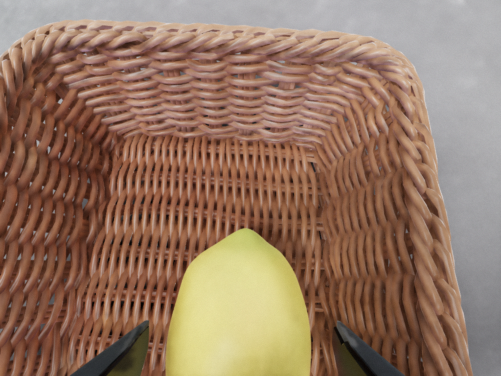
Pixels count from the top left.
The point at 137,150 is positioned to the gripper's left.
Lining up the fingers on the point at 276,218 means moving them 1.7cm right and 3.1cm up.
For the fingers to line up with the point at 71,322, the hand should shift 8.9cm left.
On the wrist cam picture, the point at 137,150 is away from where the fingers aim, vertically, by 6.6cm up.
Only counting the approach direction, the point at 137,150 is forward of the fingertip plane by 7.9cm.
